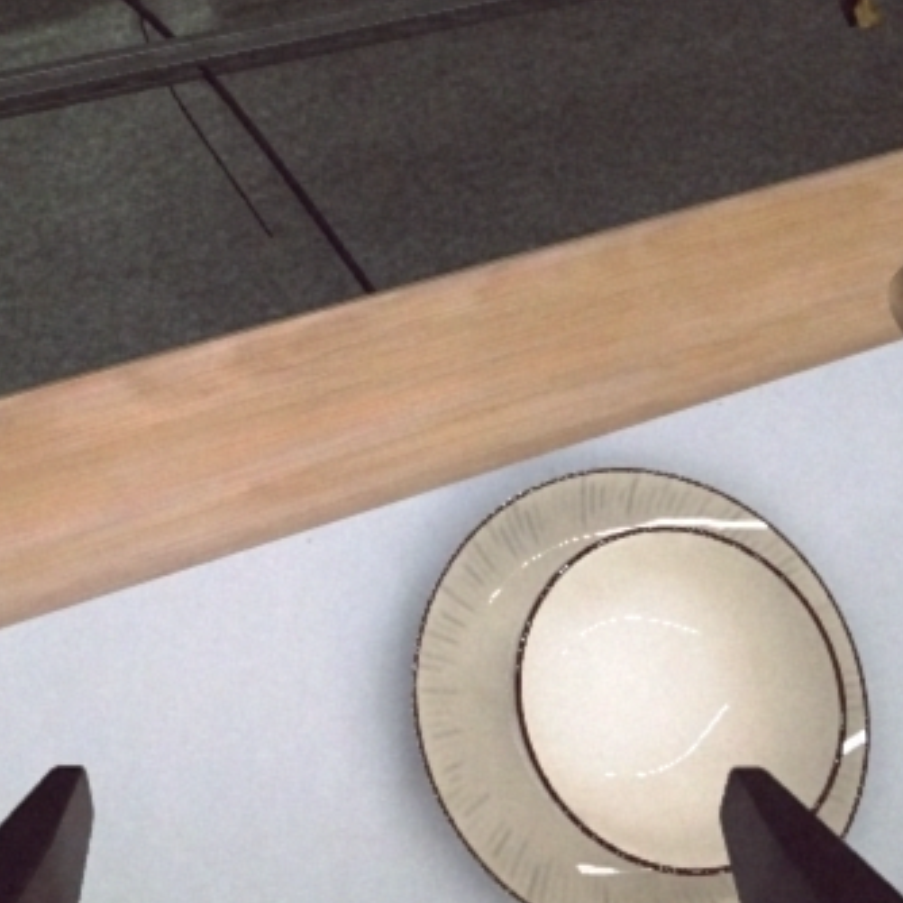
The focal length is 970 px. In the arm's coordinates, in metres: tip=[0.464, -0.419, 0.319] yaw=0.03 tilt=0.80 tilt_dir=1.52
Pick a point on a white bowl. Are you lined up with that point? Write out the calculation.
White bowl: pixel (690, 693)
Spot straight below the gripper: (319, 753)
Offset right in the image ≈ 0.148 m
Offset up in the image ≈ 0.023 m
Image right, in the arm's axes = (cos(yaw), sin(yaw)) = (cos(0.03), sin(0.03)) = (1.000, 0.030)
Image up, in the arm's axes = (-sin(yaw), cos(yaw)) = (-0.030, 1.000)
Move = offset right * image right + offset up * image up = 0.148 * (1.000, 0.030) + 0.023 * (-0.030, 1.000) = (0.147, 0.027) m
Target = tip + move = (0.464, -0.419) + (0.147, 0.027) = (0.611, -0.392) m
Distance to move = sqrt(0.147^2 + 0.027^2) = 0.149 m
Lined up (within 0.02 m)? 0.149 >= 0.02, so no
